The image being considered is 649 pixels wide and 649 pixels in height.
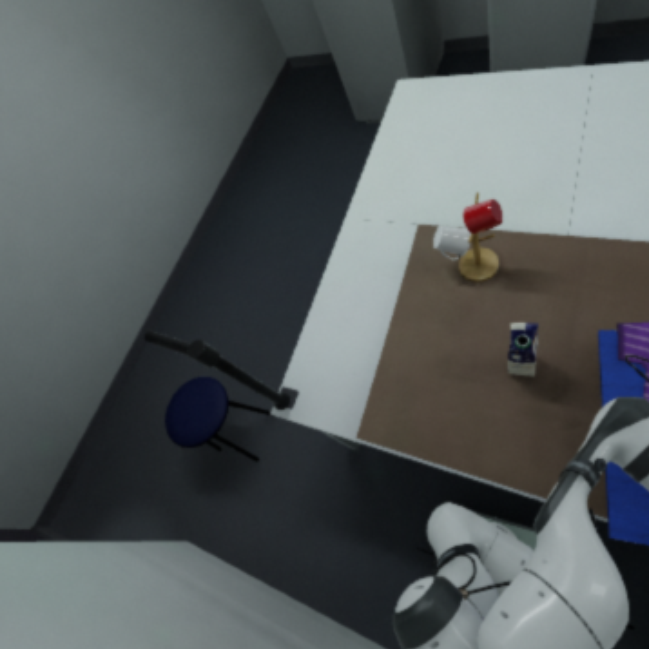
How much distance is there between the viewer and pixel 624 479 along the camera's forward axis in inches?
36.17

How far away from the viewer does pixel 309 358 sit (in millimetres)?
1475

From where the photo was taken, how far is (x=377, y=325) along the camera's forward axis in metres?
1.43

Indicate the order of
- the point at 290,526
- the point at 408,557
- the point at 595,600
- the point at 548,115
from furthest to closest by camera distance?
the point at 290,526, the point at 408,557, the point at 548,115, the point at 595,600

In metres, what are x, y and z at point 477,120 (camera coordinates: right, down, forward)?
(0.614, -0.802, 1.651)

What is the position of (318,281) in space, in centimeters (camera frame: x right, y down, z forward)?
(-1.9, -25.3, 255.7)

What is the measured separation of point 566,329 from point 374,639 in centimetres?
141.2

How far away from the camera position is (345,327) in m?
1.47

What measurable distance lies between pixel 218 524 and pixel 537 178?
206.3 cm

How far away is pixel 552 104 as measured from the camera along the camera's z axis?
155.2 centimetres

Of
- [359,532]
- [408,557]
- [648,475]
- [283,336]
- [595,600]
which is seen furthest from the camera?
[283,336]

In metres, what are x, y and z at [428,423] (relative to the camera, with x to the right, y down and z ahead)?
(0.310, 0.286, 1.230)

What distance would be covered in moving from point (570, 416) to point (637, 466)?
57.5cm

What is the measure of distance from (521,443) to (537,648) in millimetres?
724

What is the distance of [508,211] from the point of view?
4.687 feet

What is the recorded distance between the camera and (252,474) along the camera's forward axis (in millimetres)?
2189

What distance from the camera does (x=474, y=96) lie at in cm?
171.1

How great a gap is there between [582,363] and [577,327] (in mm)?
109

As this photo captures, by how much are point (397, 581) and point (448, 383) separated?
3.289 ft

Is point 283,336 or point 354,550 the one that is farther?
point 283,336

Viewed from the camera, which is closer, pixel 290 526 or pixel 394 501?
pixel 394 501

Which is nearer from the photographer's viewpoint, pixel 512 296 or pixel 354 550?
pixel 512 296

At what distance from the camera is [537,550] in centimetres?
54.3
